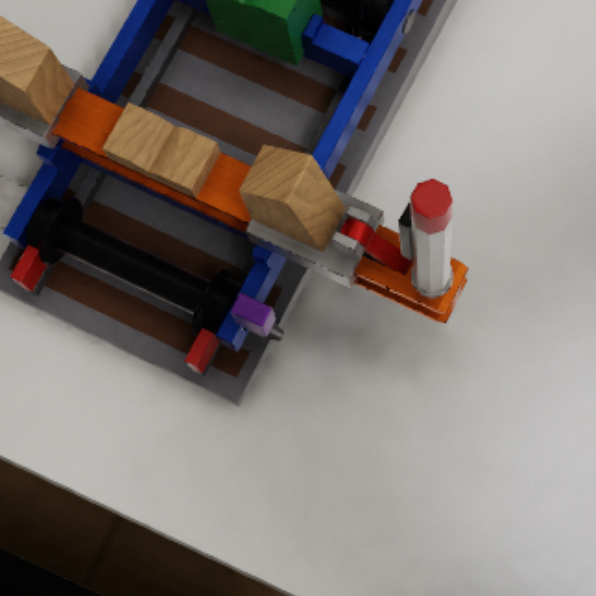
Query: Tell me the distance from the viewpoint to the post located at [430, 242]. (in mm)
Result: About 475 millimeters from the camera.
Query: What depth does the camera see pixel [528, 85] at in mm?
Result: About 654 millimeters from the camera.
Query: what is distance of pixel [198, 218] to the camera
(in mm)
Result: It's roughly 629 millimeters from the lens.
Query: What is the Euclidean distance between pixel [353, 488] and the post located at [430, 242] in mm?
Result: The distance is about 164 millimeters.
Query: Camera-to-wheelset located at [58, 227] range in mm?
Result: It's about 603 millimeters away.
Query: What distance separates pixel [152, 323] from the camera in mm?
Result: Around 617 millimeters.
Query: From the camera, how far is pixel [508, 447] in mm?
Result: Close to 596 millimeters.
